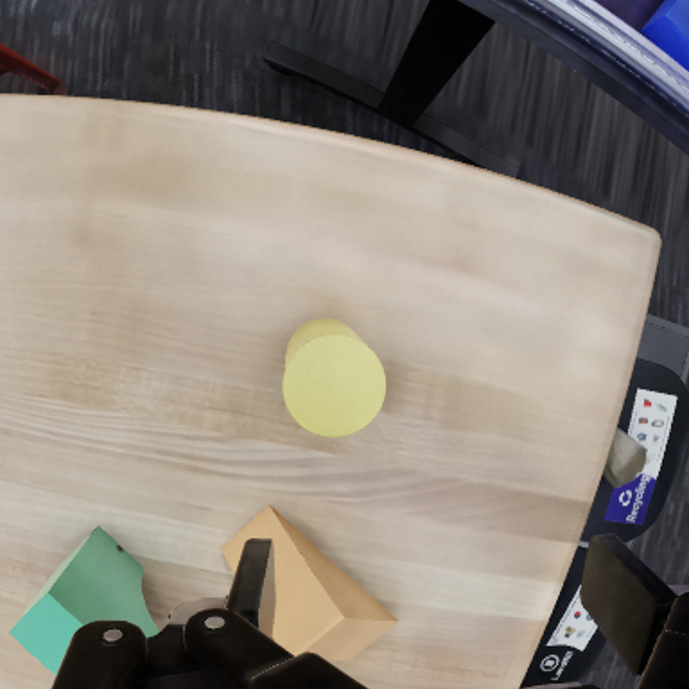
(1) How far is it from the yellow cylinder at (x=332, y=395) over to point (x=431, y=158)? [mm]
Solution: about 138 millimetres
(2) Range to the yellow cylinder at (x=332, y=395)? [mm]
Solution: about 217 millimetres
(3) please estimate depth for point (x=506, y=492)
[mm]
Solution: about 306 millimetres
(4) At what distance from the camera does point (x=144, y=296) appear? [mm]
Solution: about 281 millimetres
(5) Tell me how far into the scene point (x=185, y=401) sits, measured from the camera. [mm]
Solution: about 289 millimetres
(6) Looking at this photo, is point (x=560, y=142) or point (x=431, y=158) farther from where the picture was taken?
Solution: point (x=560, y=142)
(7) Let me check the distance from point (x=232, y=451) to point (x=144, y=296). [mm]
Solution: about 89 millimetres
(8) How far does the camera sit from point (x=232, y=451)? [mm]
Solution: about 293 millimetres
